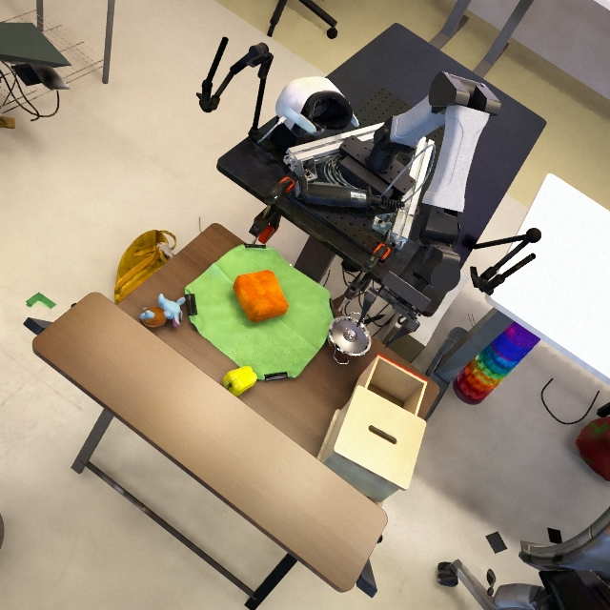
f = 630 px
distance from the wooden chest @ (387, 408) to the yellow bell pepper @ (235, 376) is roughly 0.29 meters
distance from the spot at pixel (235, 181) to the spot at pixel (238, 582) is roughly 1.02 meters
distance from the silver cookware @ (343, 328) to the orange block @ (256, 302) is roughly 0.20 meters
distance from the spot at pixel (478, 531) to the spot at pixel (527, 393) is roughly 0.62 meters
distance from the spot at pixel (49, 100) to the spot at pixel (267, 315) is roughly 1.69 meters
The range from the camera to the yellow bell pepper @ (235, 376) is 1.18 meters.
The wooden chest @ (387, 408) is at a depth of 1.17 meters.
